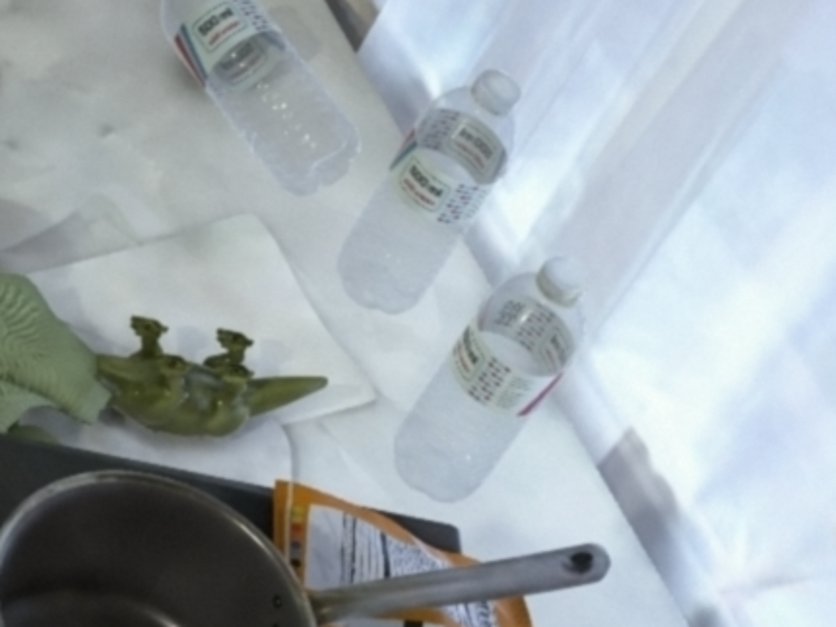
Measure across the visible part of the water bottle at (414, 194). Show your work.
Actual size ≈ 6.2 cm
Endpoints: (383, 176), (467, 227)
Apparent size = √((467 - 383)² + (227 - 176)²) = 98 px
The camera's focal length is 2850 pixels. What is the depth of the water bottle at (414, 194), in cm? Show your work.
Depth = focal length · actual size / apparent size = 2850 · 6.2 / 98 = 180.3 cm
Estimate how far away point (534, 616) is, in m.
1.737
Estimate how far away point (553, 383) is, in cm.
168.8
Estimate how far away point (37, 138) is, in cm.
182.1
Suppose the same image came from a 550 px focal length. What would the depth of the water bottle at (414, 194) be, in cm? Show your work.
Depth = focal length · actual size / apparent size = 550 · 6.2 / 98 = 34.8 cm
